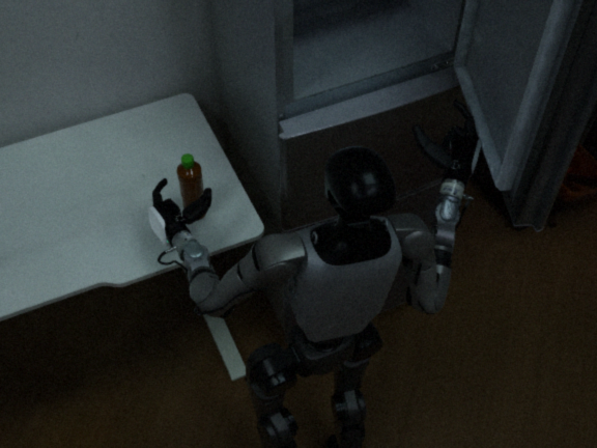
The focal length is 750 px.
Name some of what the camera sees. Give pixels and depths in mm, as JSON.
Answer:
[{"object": "fridge door", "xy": [518, 80], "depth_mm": 1505}]

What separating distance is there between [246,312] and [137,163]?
2.592ft

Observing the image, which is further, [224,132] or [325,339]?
[224,132]

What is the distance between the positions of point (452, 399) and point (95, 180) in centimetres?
132.9

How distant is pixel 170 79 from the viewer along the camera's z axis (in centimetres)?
224.3

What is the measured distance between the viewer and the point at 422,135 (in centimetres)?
168.8

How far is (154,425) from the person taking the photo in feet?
7.861

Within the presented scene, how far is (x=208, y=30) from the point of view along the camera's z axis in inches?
85.59

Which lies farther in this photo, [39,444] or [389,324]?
[389,324]

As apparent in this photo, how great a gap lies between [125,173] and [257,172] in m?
0.378

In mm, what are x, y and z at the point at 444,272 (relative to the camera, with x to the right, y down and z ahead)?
(312, 103, 1636)

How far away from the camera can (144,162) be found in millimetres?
2105

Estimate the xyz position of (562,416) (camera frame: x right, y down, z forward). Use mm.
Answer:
(838, 612, 2445)

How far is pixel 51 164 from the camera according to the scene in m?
2.097

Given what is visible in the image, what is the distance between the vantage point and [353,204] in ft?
4.254

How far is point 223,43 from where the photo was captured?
2064mm

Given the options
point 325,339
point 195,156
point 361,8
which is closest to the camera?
point 325,339

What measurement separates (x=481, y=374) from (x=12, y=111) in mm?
1688
